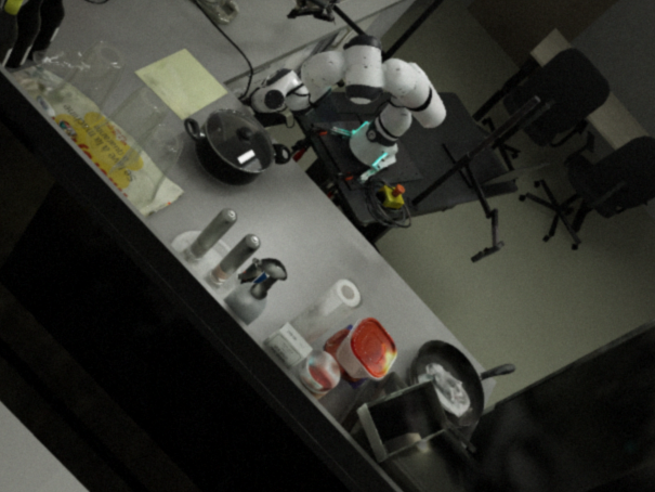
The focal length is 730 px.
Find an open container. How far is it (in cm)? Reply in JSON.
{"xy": [378, 426], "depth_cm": 197.4}
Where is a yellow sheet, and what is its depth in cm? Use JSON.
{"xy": [178, 80], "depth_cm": 242.7}
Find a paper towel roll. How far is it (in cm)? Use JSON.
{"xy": [326, 311], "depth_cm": 199.9}
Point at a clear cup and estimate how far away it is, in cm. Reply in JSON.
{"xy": [79, 99], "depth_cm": 200.3}
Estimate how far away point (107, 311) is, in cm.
236.5
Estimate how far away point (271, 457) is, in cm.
235.6
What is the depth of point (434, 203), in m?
2.984
